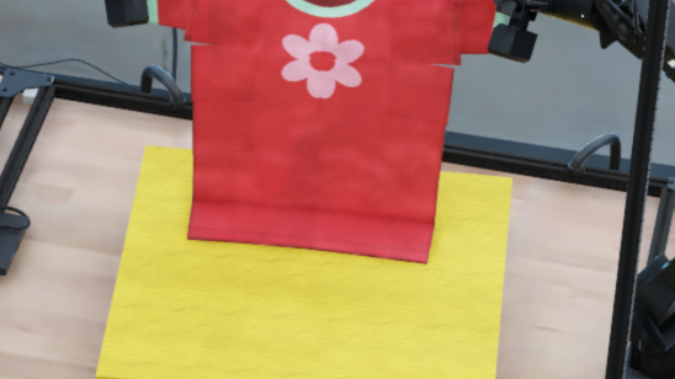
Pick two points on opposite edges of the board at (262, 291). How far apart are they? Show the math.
Actual span: about 48.5 cm
Endpoints: (115, 279), (501, 313)
Apparent span = sqrt((501 - 115)^2 + (313 - 279)^2) = 387 px
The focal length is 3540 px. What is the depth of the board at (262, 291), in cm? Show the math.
Distance = focal length * actual span / apparent span = 3540 * 48.5 / 387 = 443.6 cm
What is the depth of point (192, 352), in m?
4.346
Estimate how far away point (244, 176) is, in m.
4.537
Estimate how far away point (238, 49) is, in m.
4.440
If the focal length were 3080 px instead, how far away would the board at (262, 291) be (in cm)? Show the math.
Distance = focal length * actual span / apparent span = 3080 * 48.5 / 387 = 386.0 cm
